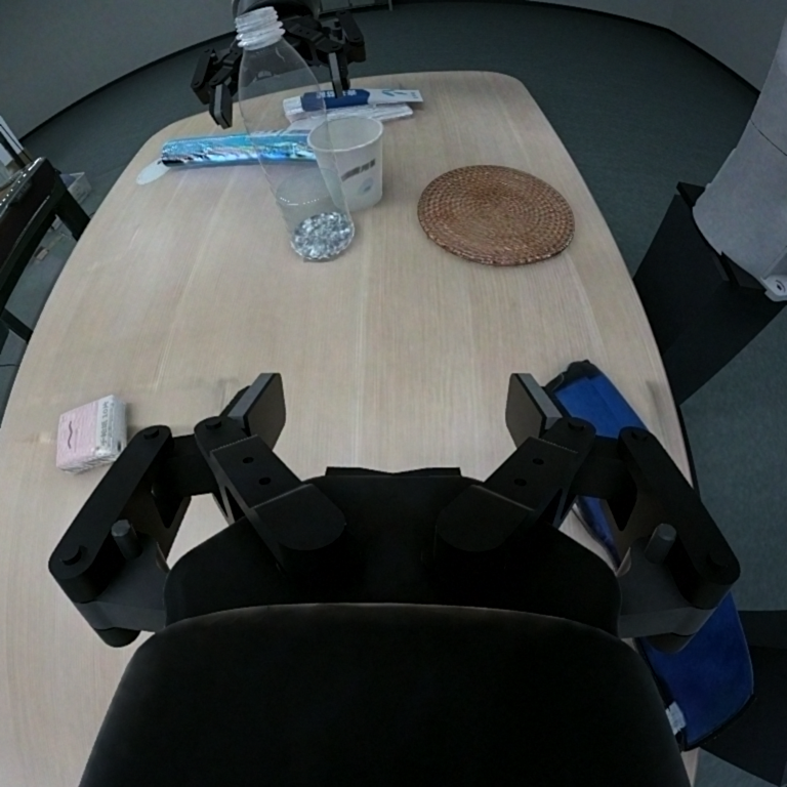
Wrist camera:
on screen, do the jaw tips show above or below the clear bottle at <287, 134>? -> Below.
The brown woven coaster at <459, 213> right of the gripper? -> Yes.
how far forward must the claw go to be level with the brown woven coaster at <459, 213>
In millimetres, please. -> Around 252 millimetres.
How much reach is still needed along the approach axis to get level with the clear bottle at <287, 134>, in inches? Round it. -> Around 5 inches.
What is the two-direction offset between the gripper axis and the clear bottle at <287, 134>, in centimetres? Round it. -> Left 7 centimetres; up 13 centimetres.
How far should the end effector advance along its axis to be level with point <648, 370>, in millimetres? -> Around 115 millimetres.
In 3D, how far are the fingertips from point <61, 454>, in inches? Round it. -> Around 12 inches.
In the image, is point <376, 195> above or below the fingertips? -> Above.
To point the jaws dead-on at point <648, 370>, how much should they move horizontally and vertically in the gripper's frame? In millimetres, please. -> Right 198 millimetres; down 35 millimetres.
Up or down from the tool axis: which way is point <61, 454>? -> Down.
